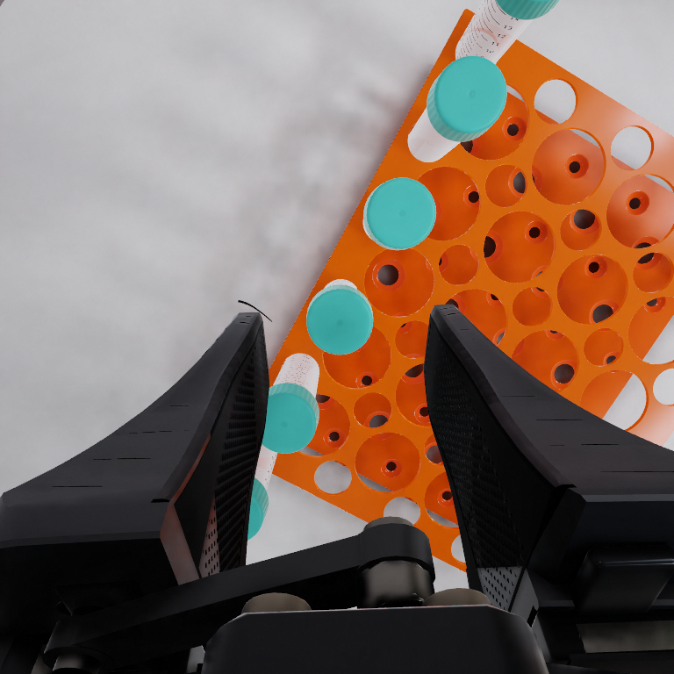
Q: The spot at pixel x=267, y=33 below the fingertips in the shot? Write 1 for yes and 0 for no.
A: 0.
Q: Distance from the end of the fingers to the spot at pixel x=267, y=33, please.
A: I'd put it at 19.5 cm.
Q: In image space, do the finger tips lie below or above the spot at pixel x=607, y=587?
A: In the 2D image, the finger tips are above the spot at pixel x=607, y=587.
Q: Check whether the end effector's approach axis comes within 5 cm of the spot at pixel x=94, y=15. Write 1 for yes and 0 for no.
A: 0
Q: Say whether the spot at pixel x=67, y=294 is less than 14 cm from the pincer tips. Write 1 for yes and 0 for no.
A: 0
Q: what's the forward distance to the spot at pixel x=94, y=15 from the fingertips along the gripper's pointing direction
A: About 19.0 cm along the axis.
